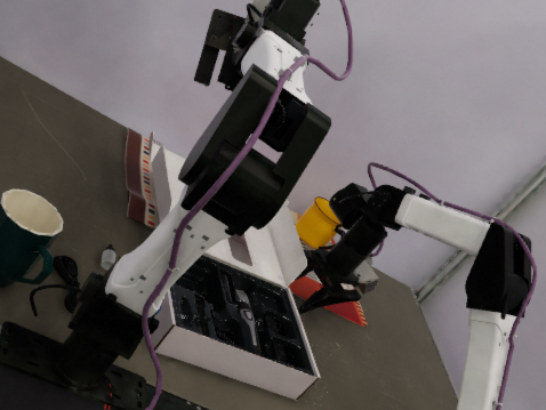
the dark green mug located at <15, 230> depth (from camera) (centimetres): 91.2
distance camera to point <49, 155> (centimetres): 130.0
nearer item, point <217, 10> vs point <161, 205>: point <217, 10>
